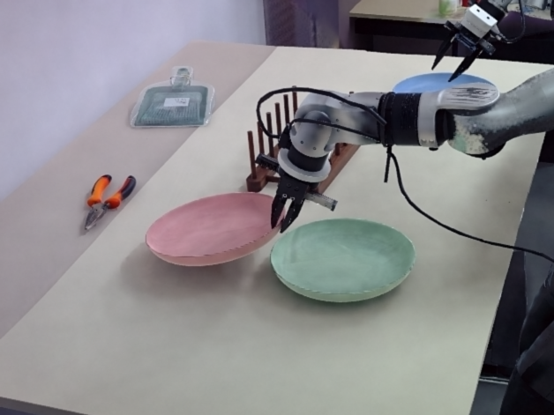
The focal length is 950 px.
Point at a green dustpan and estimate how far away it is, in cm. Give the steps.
Pixel: (179, 94)
Endpoints: (139, 96), (215, 96)
Apparent size = 215 - 139 = 76 px
True size: about 13.9 cm
Distance from the camera = focal length * true size / apparent size = 950 * 13.9 / 76 = 173.8 cm
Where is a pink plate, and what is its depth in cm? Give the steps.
Pixel: (224, 226)
Endpoints: (148, 246), (285, 212)
Apparent size = sqrt((285 - 148)^2 + (246 - 212)^2) = 141 px
True size: about 18.9 cm
Distance from the camera = focal length * true size / apparent size = 950 * 18.9 / 141 = 127.3 cm
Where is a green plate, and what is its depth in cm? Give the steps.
Pixel: (383, 255)
Endpoints: (269, 259), (415, 259)
Apparent size = 415 - 269 = 146 px
True size: about 19.1 cm
Distance from the camera = focal length * true size / apparent size = 950 * 19.1 / 146 = 124.3 cm
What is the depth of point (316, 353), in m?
1.110
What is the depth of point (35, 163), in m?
1.580
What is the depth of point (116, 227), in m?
1.384
